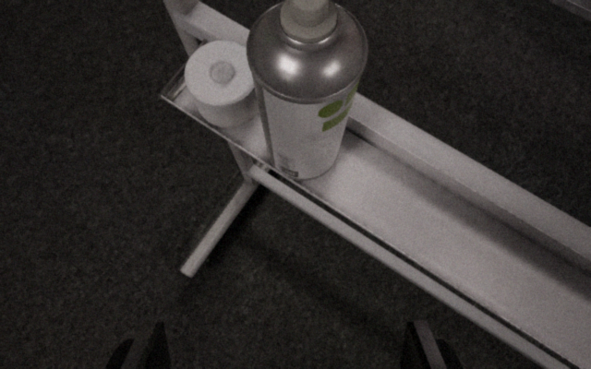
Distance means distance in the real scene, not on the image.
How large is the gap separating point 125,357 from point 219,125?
24.7cm

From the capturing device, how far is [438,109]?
1.08 metres

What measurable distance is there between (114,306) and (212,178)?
404 mm

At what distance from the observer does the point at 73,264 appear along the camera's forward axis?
960 mm

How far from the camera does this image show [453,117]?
1.07m

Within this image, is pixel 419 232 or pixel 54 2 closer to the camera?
pixel 419 232

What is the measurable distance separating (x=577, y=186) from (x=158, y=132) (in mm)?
1170

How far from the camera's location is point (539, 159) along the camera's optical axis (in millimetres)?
1039

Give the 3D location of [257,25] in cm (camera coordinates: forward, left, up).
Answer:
(20.7, 2.1, 8.8)

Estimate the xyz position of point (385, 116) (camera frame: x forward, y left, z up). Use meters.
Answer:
(0.326, -0.079, 0.059)

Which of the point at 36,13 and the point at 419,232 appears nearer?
the point at 419,232

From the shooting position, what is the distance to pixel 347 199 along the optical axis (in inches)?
12.85

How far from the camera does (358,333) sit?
914mm

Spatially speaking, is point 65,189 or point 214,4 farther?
point 214,4

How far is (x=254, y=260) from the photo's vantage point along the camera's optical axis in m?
0.96

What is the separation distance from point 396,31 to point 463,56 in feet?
0.70

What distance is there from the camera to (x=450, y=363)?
0.396 ft
